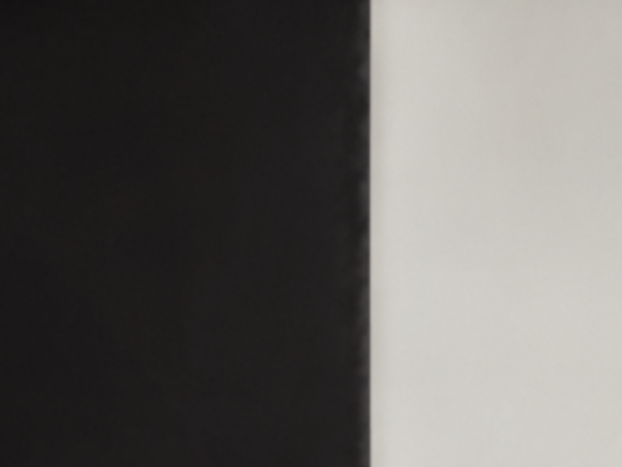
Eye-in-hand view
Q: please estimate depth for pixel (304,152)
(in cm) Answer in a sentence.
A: The camera is separated from pixel (304,152) by 13.4 cm.
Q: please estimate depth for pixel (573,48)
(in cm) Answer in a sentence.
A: The camera is separated from pixel (573,48) by 13.3 cm.
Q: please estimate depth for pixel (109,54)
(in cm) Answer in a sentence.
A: The camera is separated from pixel (109,54) by 12.8 cm.
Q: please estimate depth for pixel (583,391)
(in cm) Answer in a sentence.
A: The camera is separated from pixel (583,391) by 15.2 cm.
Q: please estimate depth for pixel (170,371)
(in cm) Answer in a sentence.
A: The camera is separated from pixel (170,371) by 14.4 cm.
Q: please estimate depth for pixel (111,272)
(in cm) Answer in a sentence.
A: The camera is separated from pixel (111,272) by 13.8 cm.
